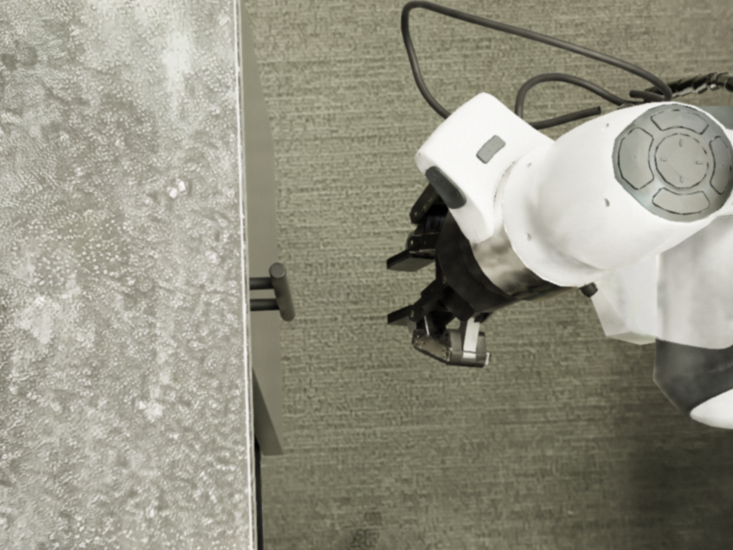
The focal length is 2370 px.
[request] Depth of point x=368, y=479 from the viewer?
A) 5.28 metres B) 2.36 metres C) 7.89 metres D) 3.53 metres
[reply] B
[request] What is the distance between the camera and point x=58, y=258?
A) 1.53 metres B) 1.04 metres
[reply] A
[request] What's the distance from my viewpoint to point x=509, y=439?
A) 2.37 metres B) 1.14 metres
[reply] A
